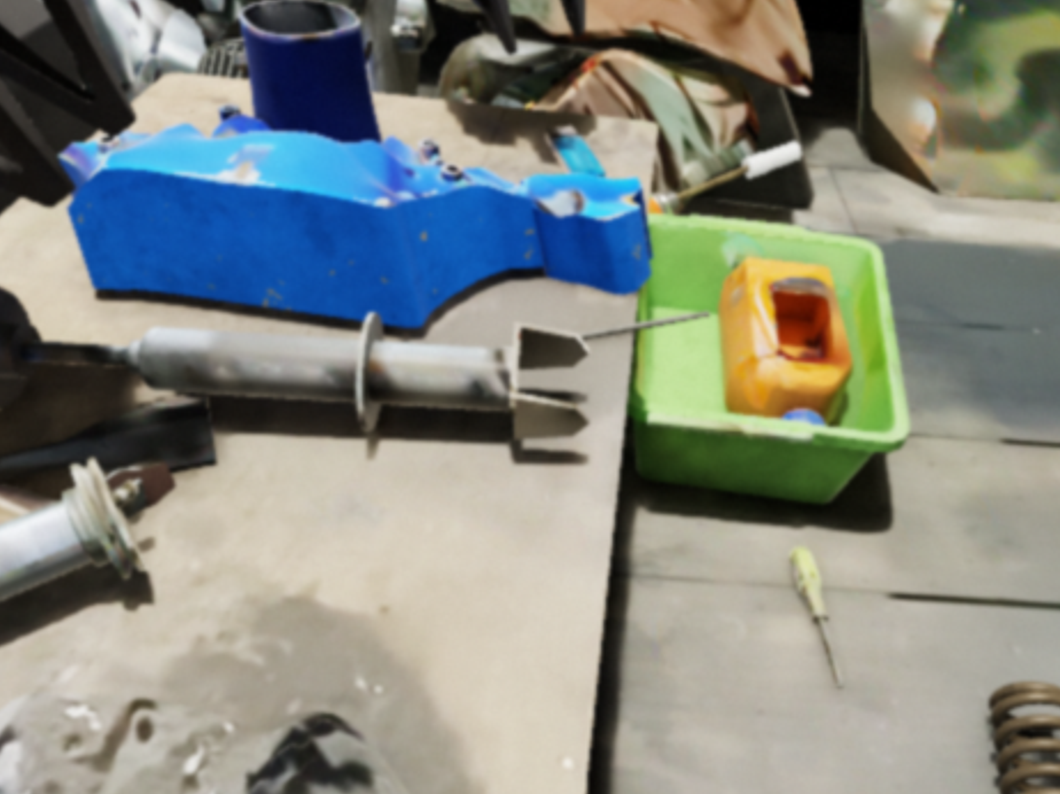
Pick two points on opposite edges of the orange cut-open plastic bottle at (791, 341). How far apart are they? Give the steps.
Physical size: about 11.4 cm
Endpoints: (720, 334), (848, 348)
Apparent size = sqrt((848 - 720)^2 + (348 - 334)^2) = 129 px
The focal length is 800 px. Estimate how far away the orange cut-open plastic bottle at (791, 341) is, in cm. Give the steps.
Distance = focal length * physical size / apparent size = 800 * 11.4 / 129 = 70.7 cm
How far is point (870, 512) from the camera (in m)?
0.658
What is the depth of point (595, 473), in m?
0.384
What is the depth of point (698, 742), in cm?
51.0
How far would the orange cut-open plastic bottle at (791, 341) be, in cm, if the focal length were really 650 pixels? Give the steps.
Distance = focal length * physical size / apparent size = 650 * 11.4 / 129 = 57.4 cm
